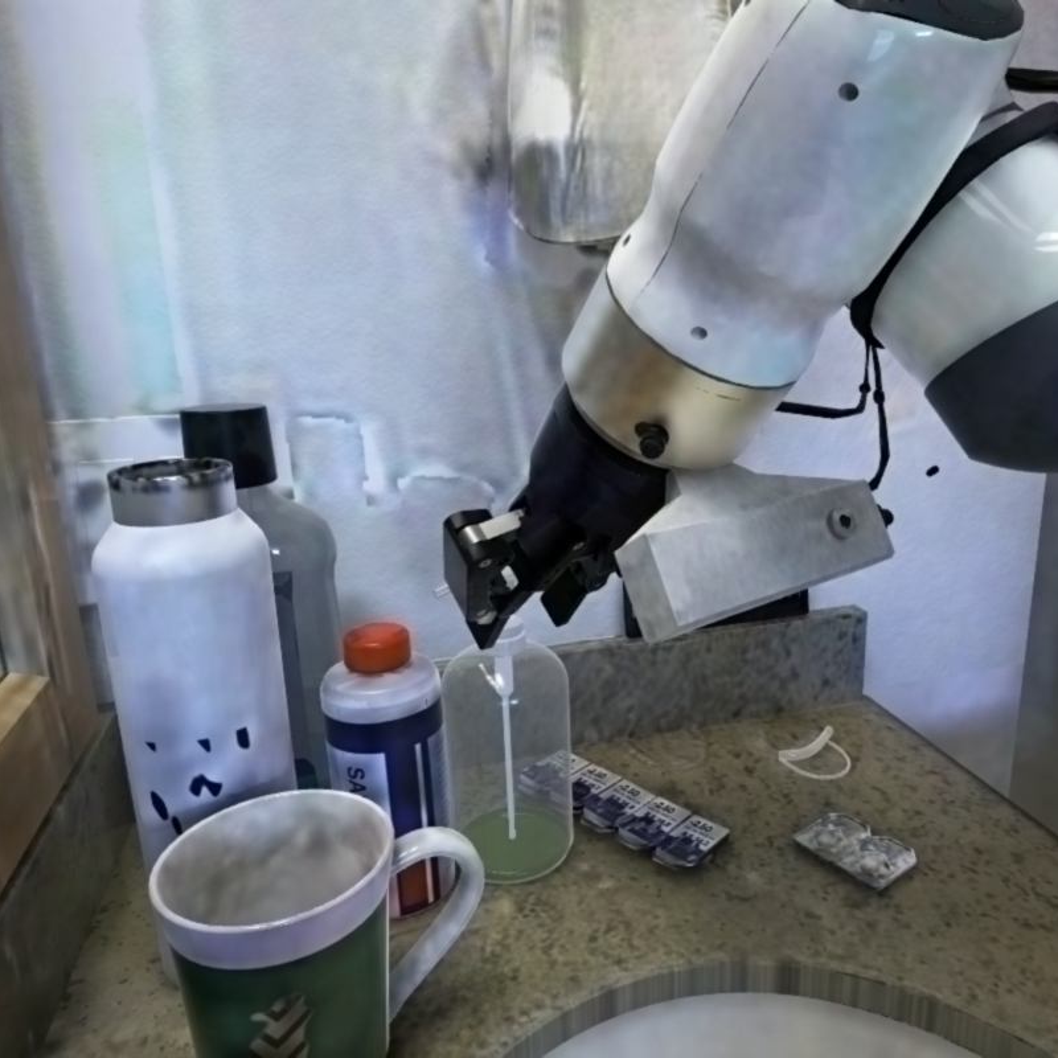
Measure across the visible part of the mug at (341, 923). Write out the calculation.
Physical size ≈ 12.5 cm
Edges: (161, 923), (466, 923)
Apparent size = 466 − 161 = 305 px
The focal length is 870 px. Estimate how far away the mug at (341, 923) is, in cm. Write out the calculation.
Distance = focal length × physical size ÷ apparent size = 870 × 12.5 ÷ 305 = 35.7 cm
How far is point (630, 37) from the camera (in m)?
0.460
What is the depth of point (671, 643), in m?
0.645
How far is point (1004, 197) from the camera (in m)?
0.297
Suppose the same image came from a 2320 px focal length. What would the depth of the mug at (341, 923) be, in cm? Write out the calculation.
Distance = focal length × physical size ÷ apparent size = 2320 × 12.5 ÷ 305 = 95.1 cm
